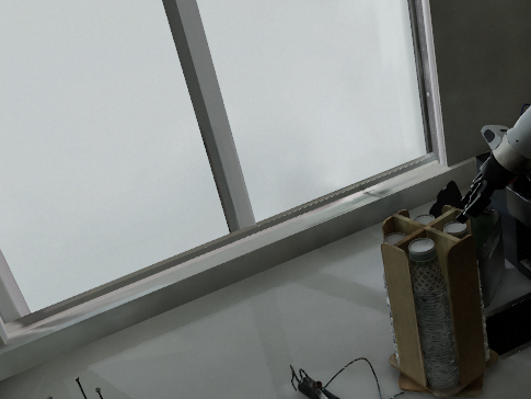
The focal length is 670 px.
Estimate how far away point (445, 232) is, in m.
1.634
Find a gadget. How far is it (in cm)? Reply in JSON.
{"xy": [312, 394], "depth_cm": 186.5}
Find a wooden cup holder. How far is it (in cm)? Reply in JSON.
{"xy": [464, 287], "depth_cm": 164.9}
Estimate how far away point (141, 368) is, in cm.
221.6
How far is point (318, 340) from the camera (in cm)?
212.2
